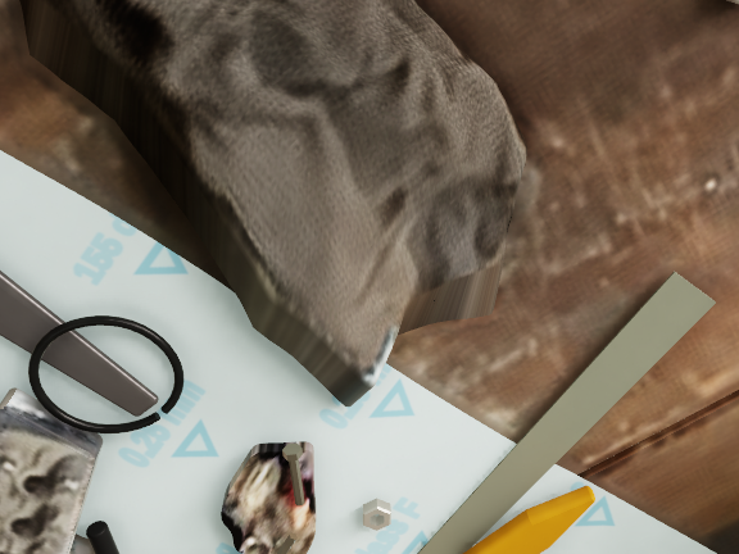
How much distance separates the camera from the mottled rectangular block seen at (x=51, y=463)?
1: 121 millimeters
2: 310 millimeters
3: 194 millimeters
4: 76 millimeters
2
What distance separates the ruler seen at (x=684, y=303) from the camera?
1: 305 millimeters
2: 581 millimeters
1
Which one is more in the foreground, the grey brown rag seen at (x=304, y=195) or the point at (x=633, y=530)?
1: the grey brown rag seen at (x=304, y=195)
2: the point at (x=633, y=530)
1
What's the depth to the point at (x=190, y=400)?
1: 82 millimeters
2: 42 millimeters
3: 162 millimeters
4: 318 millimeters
4
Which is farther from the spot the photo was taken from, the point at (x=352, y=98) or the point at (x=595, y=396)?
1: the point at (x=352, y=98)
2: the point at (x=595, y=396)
2
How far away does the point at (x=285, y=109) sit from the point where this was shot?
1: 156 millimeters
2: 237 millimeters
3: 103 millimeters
2
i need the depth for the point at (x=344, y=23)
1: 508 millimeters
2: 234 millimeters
2
